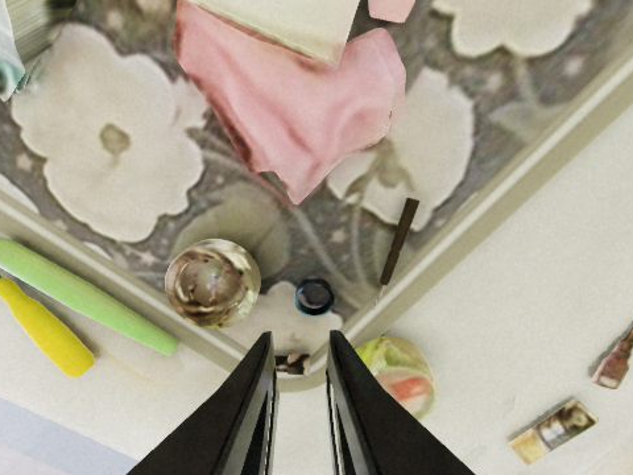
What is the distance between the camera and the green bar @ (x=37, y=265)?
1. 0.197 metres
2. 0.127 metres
2
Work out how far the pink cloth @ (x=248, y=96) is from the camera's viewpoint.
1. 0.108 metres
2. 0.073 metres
1
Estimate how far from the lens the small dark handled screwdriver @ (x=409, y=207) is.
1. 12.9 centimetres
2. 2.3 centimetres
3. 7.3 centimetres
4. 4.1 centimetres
1
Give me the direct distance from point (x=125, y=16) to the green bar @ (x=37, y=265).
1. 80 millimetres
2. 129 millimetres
2
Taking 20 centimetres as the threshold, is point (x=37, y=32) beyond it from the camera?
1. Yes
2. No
2
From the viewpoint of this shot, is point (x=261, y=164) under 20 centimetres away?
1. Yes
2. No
1
